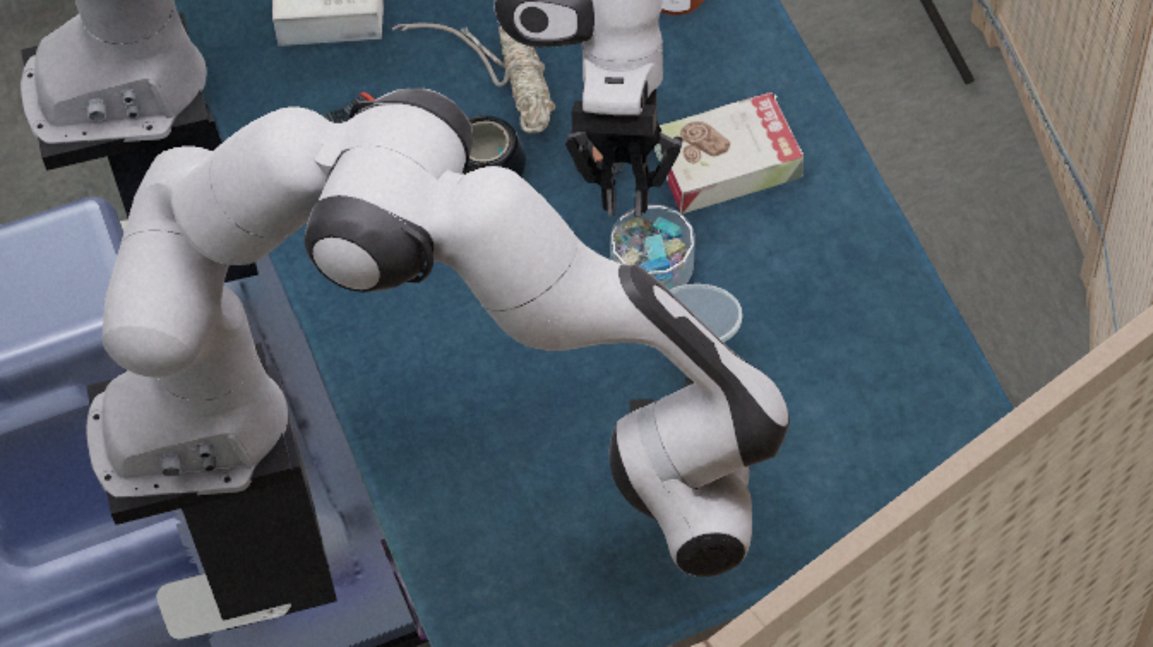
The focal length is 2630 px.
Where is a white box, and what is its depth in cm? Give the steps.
Position in the image: (357, 5)
Edge pixels: (272, 12), (383, 4)
Apparent size = sqrt((383 - 272)**2 + (12 - 4)**2) = 111 px
Physical size ~ 13.6 cm
Distance from the camera = focal length * physical size / apparent size = 2630 * 13.6 / 111 = 322.2 cm
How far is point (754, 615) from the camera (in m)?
1.782
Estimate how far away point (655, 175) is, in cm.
296.9
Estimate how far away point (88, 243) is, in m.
3.082
